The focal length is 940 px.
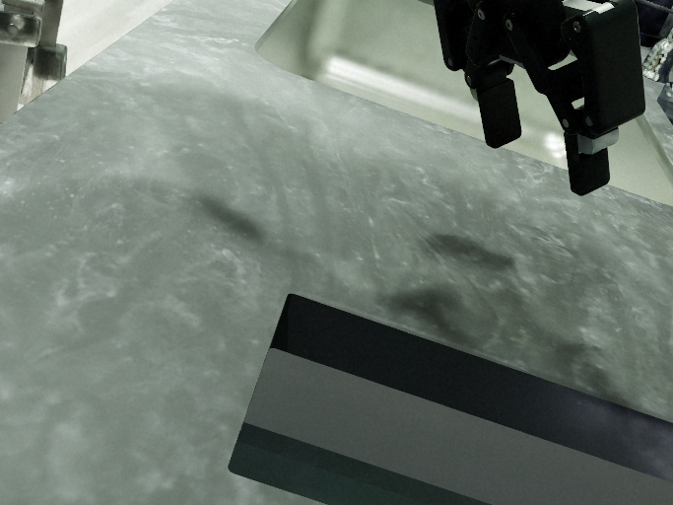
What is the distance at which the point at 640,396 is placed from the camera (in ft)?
1.56

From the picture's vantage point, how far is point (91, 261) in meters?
0.43

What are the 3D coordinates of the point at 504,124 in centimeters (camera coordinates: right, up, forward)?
(9.9, 7.5, 55.2)

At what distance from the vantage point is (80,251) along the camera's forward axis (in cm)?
43.1

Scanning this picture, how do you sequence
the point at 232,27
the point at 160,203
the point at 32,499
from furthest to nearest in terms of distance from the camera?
the point at 232,27 → the point at 160,203 → the point at 32,499

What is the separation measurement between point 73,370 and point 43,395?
0.75 inches

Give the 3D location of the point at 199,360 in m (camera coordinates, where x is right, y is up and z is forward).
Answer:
(-0.056, -0.044, 0.387)

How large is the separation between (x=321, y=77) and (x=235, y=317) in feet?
2.85

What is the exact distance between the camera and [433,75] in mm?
1273

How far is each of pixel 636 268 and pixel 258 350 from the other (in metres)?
0.32

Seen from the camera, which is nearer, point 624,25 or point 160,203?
point 624,25

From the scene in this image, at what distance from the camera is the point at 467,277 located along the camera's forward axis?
0.53 meters

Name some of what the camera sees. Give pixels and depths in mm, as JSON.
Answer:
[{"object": "small side faucet", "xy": [664, 60], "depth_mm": 1190}]

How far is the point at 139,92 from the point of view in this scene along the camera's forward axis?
2.031ft

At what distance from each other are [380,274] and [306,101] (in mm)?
245

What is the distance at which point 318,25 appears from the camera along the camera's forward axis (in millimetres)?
1247

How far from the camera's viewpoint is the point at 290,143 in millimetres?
624

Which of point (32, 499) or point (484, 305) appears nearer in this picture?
point (32, 499)
